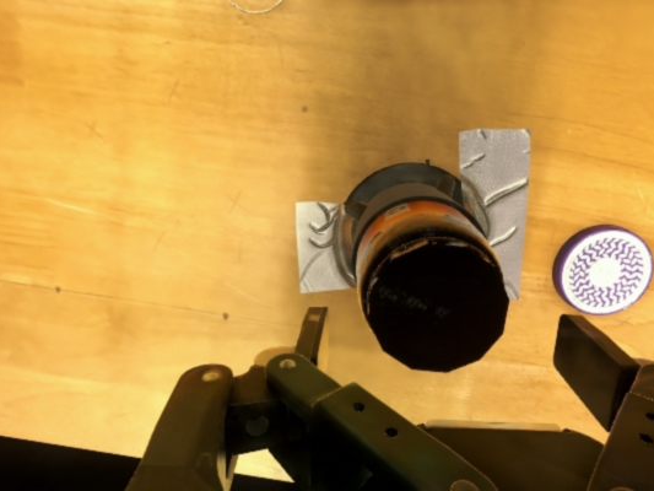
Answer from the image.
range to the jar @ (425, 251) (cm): 17.9
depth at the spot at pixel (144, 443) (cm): 37.8
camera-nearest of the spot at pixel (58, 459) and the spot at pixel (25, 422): spot at pixel (25, 422)
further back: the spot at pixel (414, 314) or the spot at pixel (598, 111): spot at pixel (598, 111)
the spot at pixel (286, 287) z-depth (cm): 32.7
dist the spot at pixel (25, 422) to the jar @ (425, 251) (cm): 39.9
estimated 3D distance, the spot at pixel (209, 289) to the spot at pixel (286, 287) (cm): 6.1
